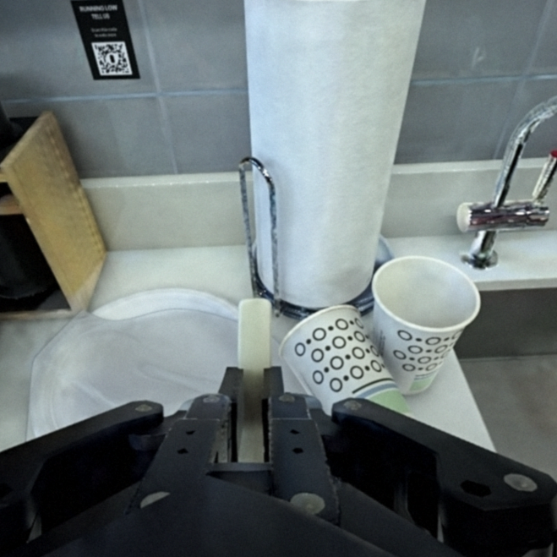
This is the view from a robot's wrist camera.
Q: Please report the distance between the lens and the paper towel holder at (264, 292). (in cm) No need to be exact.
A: 50 cm
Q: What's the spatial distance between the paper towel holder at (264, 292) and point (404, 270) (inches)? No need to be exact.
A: 6 in
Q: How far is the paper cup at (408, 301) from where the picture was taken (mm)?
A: 440 mm
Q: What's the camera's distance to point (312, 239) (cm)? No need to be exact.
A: 40 cm
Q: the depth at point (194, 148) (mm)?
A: 521 mm
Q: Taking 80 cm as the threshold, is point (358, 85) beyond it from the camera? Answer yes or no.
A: no
